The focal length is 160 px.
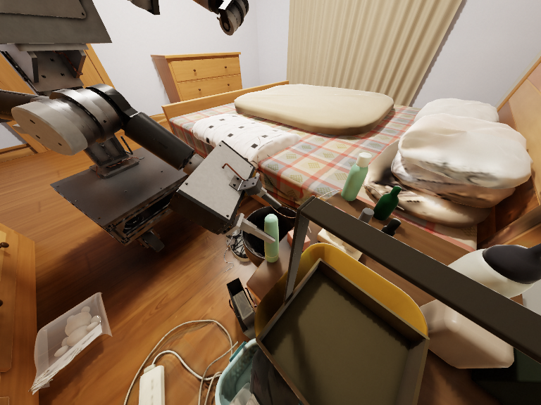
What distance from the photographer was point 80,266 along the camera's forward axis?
0.900m

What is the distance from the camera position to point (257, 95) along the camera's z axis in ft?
5.061

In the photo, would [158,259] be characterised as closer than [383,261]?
No

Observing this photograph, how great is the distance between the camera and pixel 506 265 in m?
0.267

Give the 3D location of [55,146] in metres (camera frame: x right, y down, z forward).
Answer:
(-0.236, -0.061, 0.180)

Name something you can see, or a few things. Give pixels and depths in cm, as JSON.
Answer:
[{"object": "dark green bottle", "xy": [382, 207], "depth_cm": 47.7}, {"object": "white bed pillow", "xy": [451, 142], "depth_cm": 56.1}, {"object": "translucent bag", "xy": [59, 339], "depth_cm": 63.0}, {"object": "dark tray", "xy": [354, 367], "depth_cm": 22.3}, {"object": "blanket", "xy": [230, 125], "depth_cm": 112.3}]

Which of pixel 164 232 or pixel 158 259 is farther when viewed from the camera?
pixel 164 232

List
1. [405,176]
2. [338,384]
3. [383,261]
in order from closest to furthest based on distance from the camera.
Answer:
[383,261], [338,384], [405,176]

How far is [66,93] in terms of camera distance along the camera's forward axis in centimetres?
17.5

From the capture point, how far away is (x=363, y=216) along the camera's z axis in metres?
0.449

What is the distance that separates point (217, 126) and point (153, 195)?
2.080 ft

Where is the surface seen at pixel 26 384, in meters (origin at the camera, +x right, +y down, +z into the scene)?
(-0.829, 0.621, 0.558)

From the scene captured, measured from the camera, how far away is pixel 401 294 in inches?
11.56

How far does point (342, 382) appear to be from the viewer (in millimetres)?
214

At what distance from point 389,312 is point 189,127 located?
150.4 cm

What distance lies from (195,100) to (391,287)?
1.917m

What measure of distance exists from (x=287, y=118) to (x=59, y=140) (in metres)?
1.219

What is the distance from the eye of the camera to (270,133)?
40.45 inches
